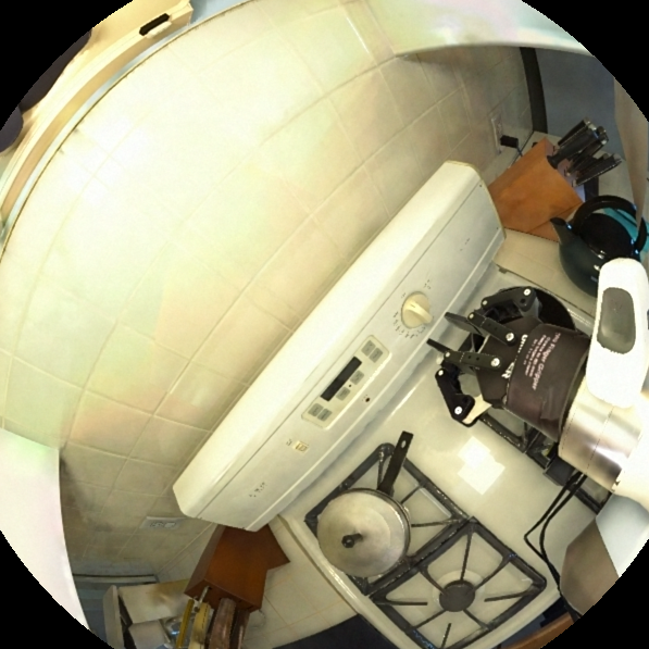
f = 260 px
please estimate depth for the silver pot lid located at <370, 518>
32.0 centimetres

Depth estimate for the spot at <220, 349>, please.
33.5 centimetres

The oven dial located at <416, 307> to the burner grate located at <507, 553>, how far?
45.3 centimetres

Is distance camera to the oven dial located at <416, 307> smaller than 67 centimetres? (Y/N)
Y

The burner grate located at <507, 553> — depth?
24.2 centimetres

Measure the straight-line distance from the spot at <144, 115> to the silver pot lid located at <370, 518>.
56.7 centimetres

What's the z-distance of the spot at <144, 115> from the camera?
14.8 centimetres

